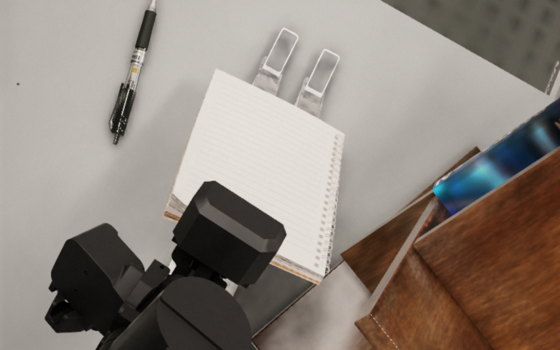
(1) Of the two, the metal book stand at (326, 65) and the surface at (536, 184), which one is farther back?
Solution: That would be the metal book stand at (326, 65).
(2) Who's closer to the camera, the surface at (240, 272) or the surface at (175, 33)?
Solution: The surface at (240, 272) is in front.
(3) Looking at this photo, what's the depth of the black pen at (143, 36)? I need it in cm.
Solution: It's 87.9 cm away.
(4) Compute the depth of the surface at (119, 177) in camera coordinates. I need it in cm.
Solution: Maybe 86.6 cm.
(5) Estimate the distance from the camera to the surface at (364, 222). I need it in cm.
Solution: About 91.4 cm from the camera.
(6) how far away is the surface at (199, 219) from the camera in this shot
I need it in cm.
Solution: Close to 57.5 cm.
